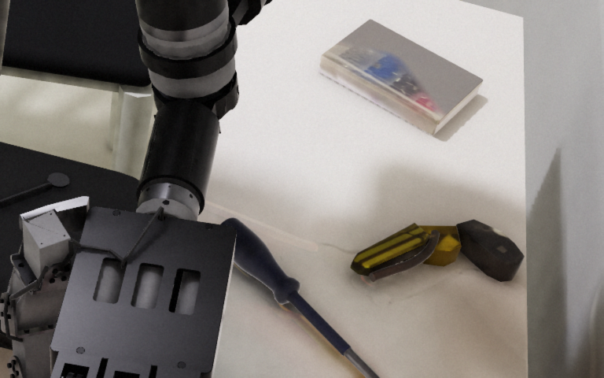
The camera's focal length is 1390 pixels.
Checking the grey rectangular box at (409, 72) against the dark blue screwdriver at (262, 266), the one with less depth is the dark blue screwdriver.
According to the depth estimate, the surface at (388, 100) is 4.9 ft from the camera.
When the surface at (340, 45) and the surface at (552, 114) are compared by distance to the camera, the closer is the surface at (340, 45).
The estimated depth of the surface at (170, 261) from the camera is 3.2 ft.
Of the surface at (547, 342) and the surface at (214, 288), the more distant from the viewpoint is the surface at (547, 342).
